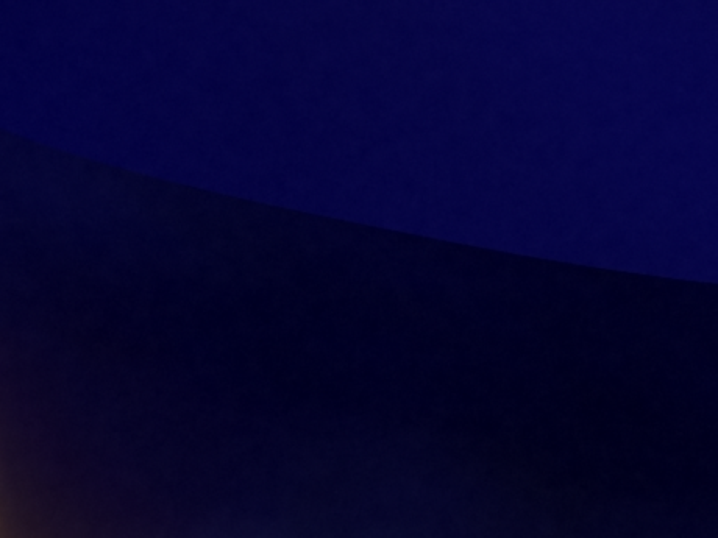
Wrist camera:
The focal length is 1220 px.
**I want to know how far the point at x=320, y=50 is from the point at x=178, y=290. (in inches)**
0.4 inches.

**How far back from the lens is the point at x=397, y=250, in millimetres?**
35 millimetres.

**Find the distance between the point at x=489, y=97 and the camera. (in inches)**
1.5 inches.

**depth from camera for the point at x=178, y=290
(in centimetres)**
3.8 centimetres.

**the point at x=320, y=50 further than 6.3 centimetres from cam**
No.

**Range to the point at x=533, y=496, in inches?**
1.4 inches.

